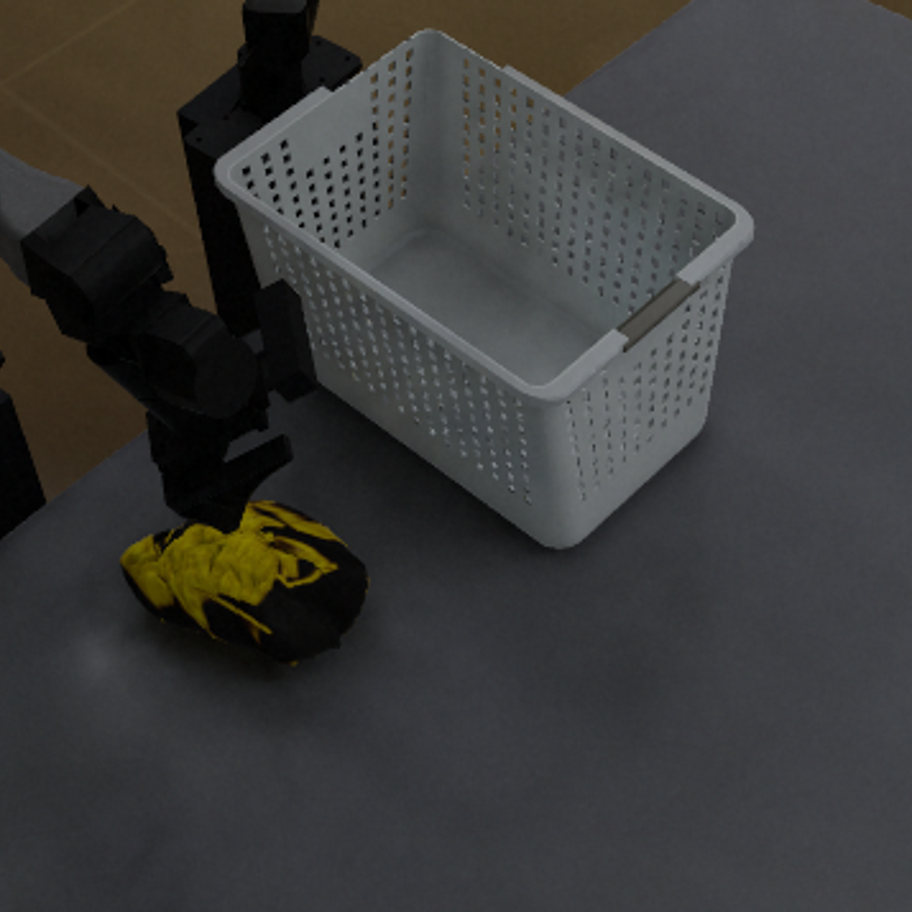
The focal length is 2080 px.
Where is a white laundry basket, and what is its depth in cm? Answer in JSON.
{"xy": [473, 353], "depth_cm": 156.7}
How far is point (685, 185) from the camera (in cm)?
167.8
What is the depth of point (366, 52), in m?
2.982
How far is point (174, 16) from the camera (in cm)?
303.7
